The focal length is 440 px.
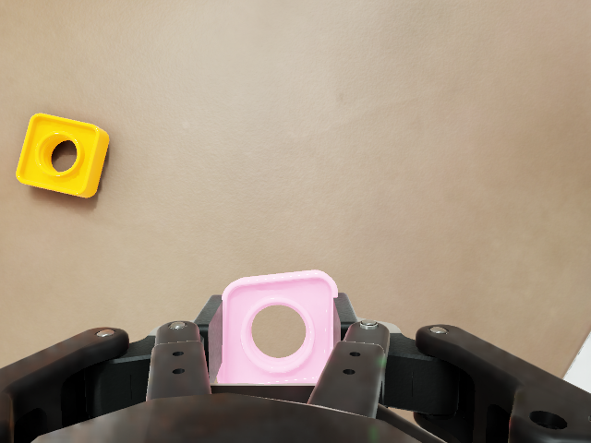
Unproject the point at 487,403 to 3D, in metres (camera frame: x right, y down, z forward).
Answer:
(0.043, 0.041, 0.100)

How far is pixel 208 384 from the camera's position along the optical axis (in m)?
0.086

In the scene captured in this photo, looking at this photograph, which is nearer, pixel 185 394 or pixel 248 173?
pixel 185 394

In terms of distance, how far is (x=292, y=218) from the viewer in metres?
0.272

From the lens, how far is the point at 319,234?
27.1 cm

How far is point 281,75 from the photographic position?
278 mm

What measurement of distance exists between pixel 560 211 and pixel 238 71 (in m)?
0.216

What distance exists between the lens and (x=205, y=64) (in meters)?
0.279

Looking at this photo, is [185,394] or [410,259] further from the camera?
[410,259]

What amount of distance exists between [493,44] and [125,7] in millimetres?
234

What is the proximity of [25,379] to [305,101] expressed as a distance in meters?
0.221

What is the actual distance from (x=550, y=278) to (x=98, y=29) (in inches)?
12.61

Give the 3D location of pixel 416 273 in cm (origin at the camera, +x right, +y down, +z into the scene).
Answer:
(7.3, 3.2, 26.8)

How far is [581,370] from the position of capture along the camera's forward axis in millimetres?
291

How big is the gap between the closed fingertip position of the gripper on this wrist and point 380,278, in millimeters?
110

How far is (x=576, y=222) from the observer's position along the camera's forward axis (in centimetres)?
26.9

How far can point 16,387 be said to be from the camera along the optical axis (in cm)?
9.3

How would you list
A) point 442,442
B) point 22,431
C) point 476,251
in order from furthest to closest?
point 476,251 → point 22,431 → point 442,442

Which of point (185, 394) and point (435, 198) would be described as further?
point (435, 198)

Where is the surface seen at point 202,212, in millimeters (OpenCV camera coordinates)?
(-57, -5, 273)

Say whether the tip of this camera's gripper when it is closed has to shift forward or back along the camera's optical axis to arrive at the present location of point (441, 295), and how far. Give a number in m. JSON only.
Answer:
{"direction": "forward", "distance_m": 0.092}

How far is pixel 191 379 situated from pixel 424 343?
63 mm

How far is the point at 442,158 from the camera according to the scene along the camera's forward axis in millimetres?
273

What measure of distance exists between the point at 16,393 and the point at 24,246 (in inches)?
8.37

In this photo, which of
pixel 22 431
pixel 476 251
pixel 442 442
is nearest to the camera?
pixel 442 442

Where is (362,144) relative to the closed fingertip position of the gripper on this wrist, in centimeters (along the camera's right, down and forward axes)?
(4.8, -8.6, 9.9)

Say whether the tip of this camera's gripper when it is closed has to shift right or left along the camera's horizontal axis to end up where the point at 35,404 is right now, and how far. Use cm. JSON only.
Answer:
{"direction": "left", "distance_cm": 5.0}
